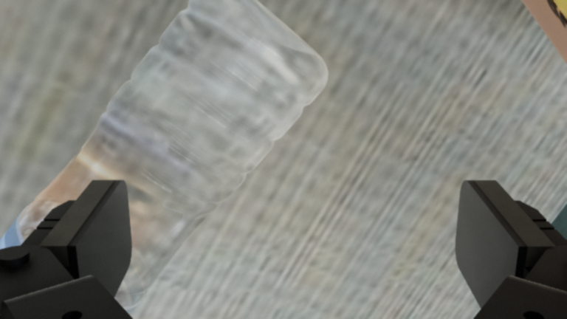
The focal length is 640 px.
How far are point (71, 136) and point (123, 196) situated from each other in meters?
0.122

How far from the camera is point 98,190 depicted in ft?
0.454

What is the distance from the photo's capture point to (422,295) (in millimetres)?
349

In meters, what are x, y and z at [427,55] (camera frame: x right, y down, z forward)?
(0.064, -0.046, 0.283)

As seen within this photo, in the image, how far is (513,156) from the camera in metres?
0.322

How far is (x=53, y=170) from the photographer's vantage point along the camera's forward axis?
0.855 ft

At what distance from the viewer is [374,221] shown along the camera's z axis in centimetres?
31.7

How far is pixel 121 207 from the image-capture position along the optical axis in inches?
5.67

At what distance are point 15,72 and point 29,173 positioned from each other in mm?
43

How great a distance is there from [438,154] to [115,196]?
20.4cm

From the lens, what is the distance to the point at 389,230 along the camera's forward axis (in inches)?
12.69

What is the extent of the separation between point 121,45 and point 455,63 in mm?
147

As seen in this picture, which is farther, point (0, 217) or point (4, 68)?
point (0, 217)

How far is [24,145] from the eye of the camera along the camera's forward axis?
9.96 inches

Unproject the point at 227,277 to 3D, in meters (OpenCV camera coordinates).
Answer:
(-0.027, 0.057, 0.309)

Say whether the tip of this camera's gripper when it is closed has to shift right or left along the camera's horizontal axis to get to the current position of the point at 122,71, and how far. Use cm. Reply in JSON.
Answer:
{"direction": "left", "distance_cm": 6.6}

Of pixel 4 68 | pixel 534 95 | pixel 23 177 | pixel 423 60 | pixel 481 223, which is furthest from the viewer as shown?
pixel 534 95

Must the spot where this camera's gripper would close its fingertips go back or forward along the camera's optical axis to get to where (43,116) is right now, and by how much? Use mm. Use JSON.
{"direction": "forward", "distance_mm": 95}

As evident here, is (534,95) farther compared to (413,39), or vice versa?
(534,95)

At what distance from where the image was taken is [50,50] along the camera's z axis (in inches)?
9.42

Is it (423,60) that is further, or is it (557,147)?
(557,147)

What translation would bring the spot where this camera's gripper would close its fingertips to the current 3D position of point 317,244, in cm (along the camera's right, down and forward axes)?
(1.4, 2.9, 16.0)

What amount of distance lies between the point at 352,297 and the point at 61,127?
6.80 inches

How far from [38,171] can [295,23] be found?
0.121 m

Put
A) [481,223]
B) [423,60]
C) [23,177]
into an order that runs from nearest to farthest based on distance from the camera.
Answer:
[481,223]
[23,177]
[423,60]

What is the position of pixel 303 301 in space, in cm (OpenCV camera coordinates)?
(1.0, 7.3, 32.9)

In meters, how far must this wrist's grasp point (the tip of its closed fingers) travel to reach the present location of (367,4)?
0.138
